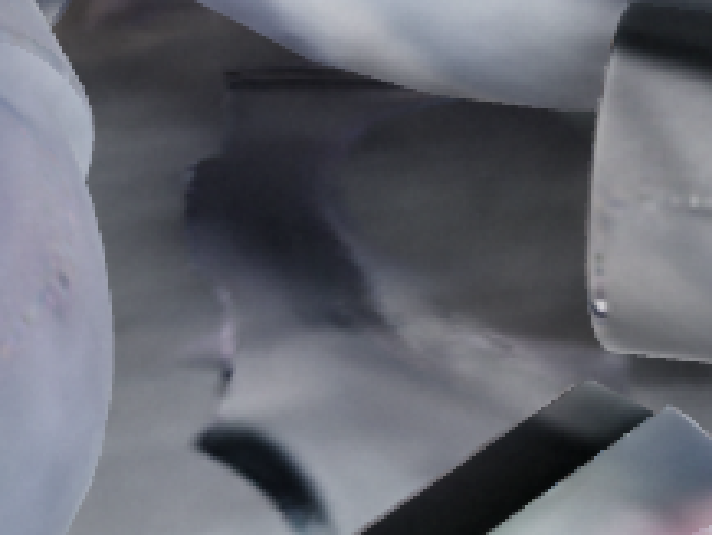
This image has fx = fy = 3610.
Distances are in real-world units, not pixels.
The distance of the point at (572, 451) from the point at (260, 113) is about 12.7 centimeters.
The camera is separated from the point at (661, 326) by 38.5 centimeters.
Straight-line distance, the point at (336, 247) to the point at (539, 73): 3.2 centimeters.
